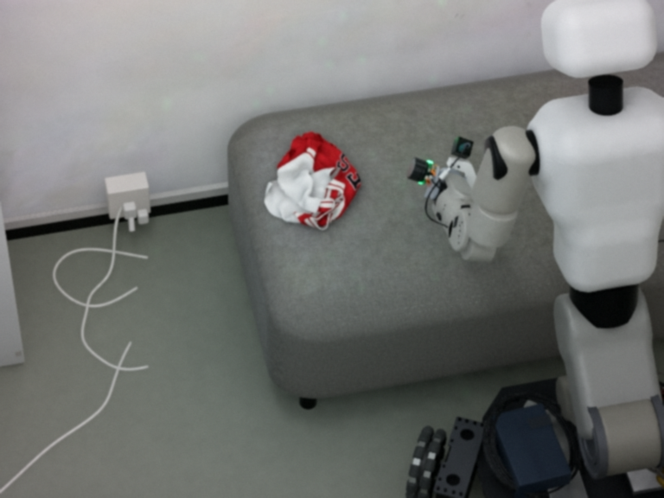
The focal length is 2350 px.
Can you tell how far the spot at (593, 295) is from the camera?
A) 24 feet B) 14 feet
B
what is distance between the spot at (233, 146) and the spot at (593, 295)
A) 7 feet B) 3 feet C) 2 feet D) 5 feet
B
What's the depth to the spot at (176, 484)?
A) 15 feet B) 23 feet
A
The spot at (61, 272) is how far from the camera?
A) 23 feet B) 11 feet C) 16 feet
C
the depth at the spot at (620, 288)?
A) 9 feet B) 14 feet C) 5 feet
B
